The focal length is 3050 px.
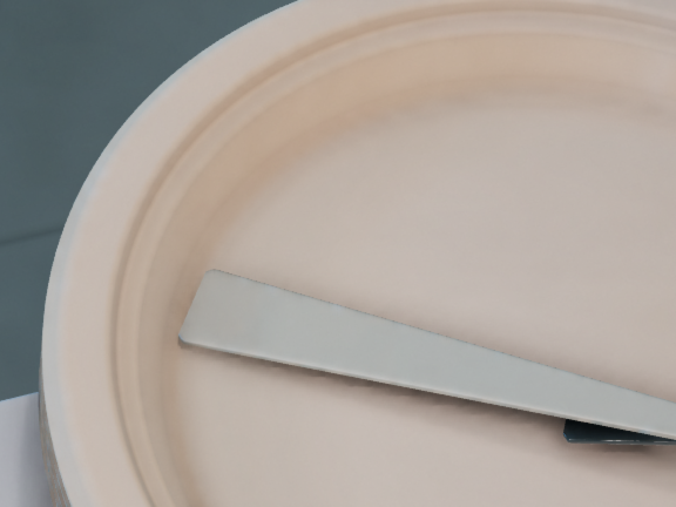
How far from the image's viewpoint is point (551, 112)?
68.4 centimetres

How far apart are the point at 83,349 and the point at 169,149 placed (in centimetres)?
5.6

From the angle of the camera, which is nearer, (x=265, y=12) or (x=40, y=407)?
(x=40, y=407)

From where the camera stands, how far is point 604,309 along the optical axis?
0.650m

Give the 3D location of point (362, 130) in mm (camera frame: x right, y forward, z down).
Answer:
(5, 674, -27)

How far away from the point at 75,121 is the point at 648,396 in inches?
47.39

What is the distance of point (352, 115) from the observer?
0.674 meters

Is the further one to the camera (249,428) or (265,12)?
(265,12)

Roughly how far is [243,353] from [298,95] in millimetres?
66

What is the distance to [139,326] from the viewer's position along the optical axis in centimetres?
62.0

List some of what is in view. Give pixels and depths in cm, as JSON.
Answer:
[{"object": "silver spoon", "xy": [351, 338], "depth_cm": 63.1}]

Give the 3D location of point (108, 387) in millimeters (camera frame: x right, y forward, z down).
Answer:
(-45, 604, 27)

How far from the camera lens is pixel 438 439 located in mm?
625

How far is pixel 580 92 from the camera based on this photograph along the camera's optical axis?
68.7 cm

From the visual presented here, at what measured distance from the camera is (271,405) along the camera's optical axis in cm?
62.6

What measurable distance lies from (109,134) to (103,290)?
3.885 ft

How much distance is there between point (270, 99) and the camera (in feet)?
2.166

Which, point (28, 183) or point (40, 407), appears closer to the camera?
point (40, 407)
